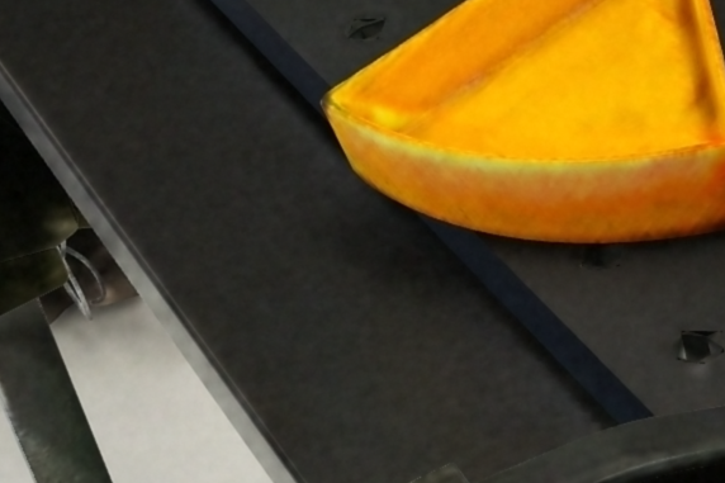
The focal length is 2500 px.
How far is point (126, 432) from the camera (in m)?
1.441
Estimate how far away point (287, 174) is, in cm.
40.6
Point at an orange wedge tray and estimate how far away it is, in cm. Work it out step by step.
Position in the image: (565, 127)
Edges: (339, 140), (719, 44)
Size in pixels = √((719 − 339)² + (140 − 44)²) = 392 px
Physical size ≈ 5.7 cm
Depth = focal length × physical size / size in pixels = 2500 × 5.7 / 392 = 36.4 cm
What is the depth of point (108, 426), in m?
1.449
